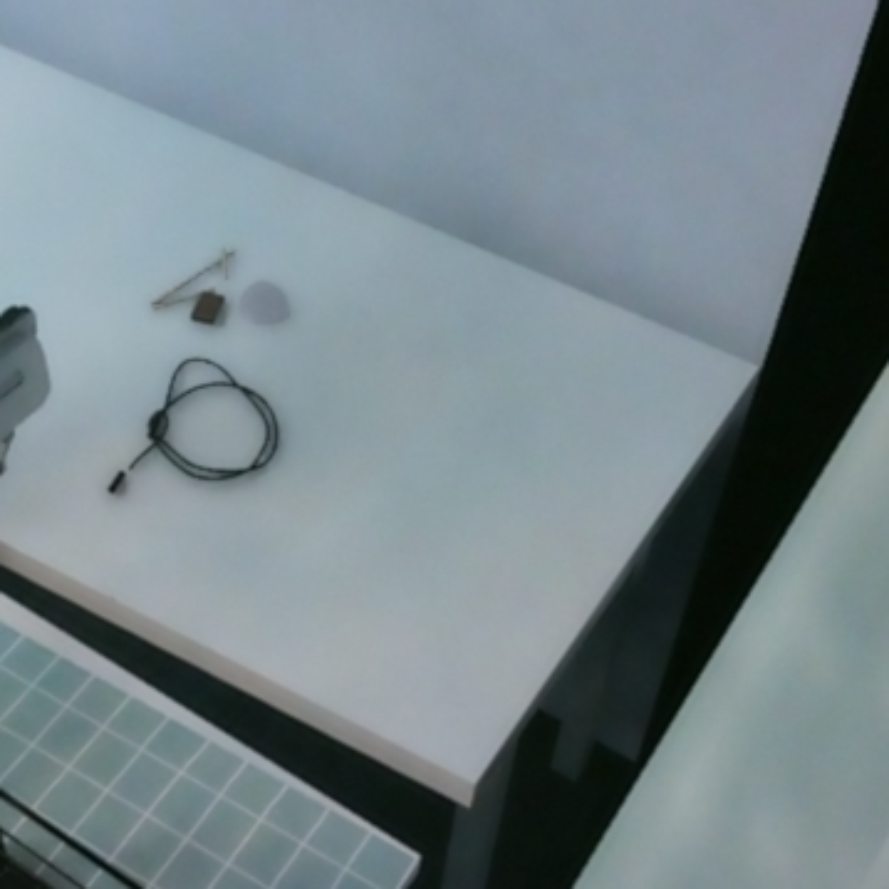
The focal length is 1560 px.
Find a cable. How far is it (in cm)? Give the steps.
Location: (162, 414)
Opposite edges: (158, 409), (267, 463)
Span in pixels = √((267 - 158)² + (463 - 409)²) = 122 px
True span ≈ 13.5 cm
Distance = focal length × true span / span in pixels = 1560 × 13.5 / 122 = 172.6 cm
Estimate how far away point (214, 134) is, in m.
2.043
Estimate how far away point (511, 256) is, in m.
1.850
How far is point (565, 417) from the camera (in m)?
1.663
